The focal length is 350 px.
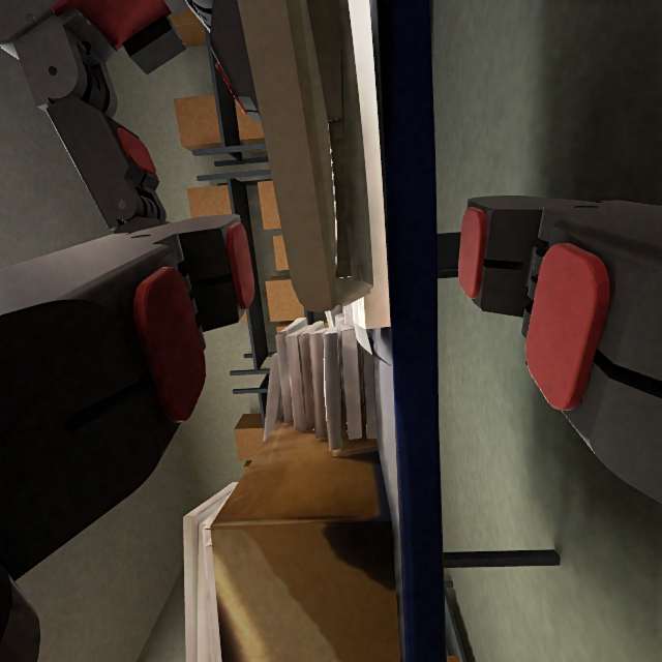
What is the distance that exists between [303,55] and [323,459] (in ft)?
1.21

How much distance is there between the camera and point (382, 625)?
282 mm

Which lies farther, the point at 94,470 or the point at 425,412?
the point at 425,412

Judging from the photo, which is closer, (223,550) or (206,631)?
(223,550)

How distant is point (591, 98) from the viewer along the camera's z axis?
1.05 metres

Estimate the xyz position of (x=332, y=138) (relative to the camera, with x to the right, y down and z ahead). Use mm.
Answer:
(1, -169, 304)

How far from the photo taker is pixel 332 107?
0.913 ft

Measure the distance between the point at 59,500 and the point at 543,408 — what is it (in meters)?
1.67

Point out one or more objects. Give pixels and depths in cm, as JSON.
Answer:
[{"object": "white box", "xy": [294, 382], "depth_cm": 49.0}]

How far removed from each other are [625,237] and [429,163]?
0.541 feet

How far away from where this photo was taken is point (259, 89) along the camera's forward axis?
96mm

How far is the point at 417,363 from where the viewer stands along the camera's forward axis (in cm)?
23.1

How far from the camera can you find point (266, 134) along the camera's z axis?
9.7cm

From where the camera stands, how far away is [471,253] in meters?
0.14

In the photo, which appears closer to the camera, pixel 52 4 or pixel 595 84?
pixel 52 4

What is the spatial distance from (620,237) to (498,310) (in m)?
0.07

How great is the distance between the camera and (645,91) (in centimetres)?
86.3

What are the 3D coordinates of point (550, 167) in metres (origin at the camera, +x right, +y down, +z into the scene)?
(0.808, -0.603, 1.274)
